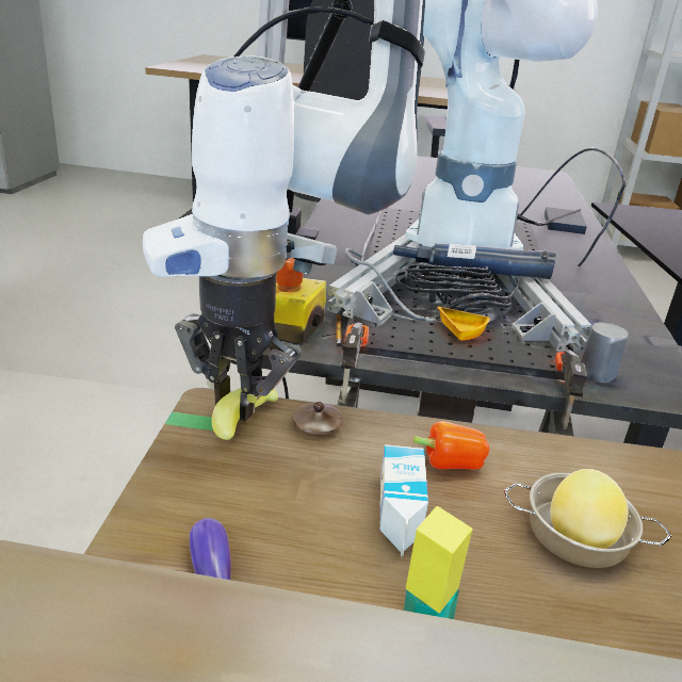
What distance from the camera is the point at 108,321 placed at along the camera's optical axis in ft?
7.82

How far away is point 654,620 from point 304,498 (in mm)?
314

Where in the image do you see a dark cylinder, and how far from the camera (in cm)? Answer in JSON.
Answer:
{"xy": [498, 258], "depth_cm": 97.4}

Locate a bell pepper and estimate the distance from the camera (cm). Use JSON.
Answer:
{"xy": [450, 440], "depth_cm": 66.6}

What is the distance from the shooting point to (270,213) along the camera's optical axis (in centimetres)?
58.6

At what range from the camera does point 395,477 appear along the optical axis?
0.61 metres

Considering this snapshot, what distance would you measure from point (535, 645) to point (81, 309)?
2.36 meters

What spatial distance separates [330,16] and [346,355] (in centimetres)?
46.6

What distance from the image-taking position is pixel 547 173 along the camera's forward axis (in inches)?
71.77

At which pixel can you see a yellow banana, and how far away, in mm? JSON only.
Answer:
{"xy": [220, 422], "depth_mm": 690}

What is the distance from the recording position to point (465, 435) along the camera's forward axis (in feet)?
2.22

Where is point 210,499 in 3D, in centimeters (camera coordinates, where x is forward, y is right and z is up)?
(62.5, -12.2, -14.8)

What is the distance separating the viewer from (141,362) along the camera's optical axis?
84.65 inches

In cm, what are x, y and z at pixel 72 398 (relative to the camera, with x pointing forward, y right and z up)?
(194.9, -78.2, -16.6)

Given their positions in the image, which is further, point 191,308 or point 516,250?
point 191,308

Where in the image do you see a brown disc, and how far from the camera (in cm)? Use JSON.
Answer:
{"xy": [304, 415], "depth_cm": 72.6}

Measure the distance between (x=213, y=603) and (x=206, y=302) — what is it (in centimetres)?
33.3

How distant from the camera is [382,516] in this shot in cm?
59.6

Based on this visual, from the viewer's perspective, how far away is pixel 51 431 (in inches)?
71.09

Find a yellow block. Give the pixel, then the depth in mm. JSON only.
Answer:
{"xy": [440, 573], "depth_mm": 467}

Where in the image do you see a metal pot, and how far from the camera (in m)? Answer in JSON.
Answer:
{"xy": [542, 504], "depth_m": 0.650}

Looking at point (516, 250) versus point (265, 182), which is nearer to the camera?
point (265, 182)

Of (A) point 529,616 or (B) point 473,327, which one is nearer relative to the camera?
(A) point 529,616
